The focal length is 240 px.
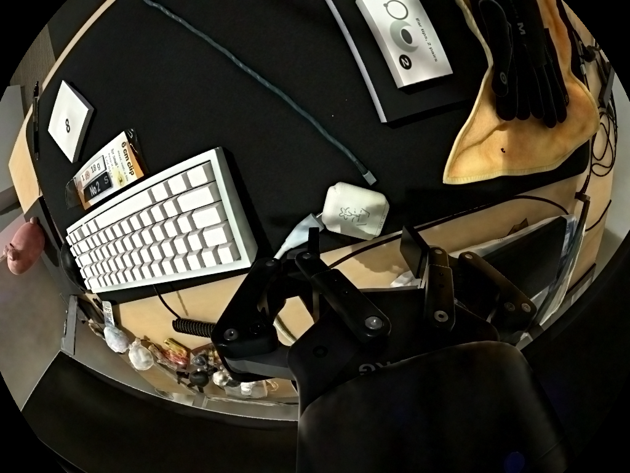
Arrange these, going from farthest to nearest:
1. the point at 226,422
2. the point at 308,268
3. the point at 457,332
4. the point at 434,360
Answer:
the point at 226,422
the point at 308,268
the point at 457,332
the point at 434,360

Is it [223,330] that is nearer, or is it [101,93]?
[223,330]

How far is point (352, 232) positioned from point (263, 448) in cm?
29.1

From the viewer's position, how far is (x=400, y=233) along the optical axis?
0.797 feet

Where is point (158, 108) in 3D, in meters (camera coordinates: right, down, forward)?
(-0.161, -0.131, 0.180)

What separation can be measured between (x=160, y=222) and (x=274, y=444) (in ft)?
0.989

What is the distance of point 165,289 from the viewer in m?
0.288

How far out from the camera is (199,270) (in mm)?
226

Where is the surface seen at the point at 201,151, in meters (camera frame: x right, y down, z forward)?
(-0.111, -0.084, 0.203)

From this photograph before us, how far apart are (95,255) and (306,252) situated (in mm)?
315

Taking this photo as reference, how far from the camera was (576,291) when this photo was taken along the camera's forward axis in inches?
11.33

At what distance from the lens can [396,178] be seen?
0.212m

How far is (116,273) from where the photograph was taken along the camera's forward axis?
232 millimetres

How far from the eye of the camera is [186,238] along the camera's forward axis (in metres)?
0.211

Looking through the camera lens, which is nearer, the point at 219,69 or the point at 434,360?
the point at 434,360

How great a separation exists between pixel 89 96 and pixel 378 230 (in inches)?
15.22

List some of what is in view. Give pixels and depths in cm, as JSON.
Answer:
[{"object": "white case", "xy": [355, 211], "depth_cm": 20.5}, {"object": "small white box", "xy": [416, 61], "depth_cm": 13.4}, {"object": "white keyboard", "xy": [199, 226], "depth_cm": 20.2}]

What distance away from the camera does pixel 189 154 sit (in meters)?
0.204
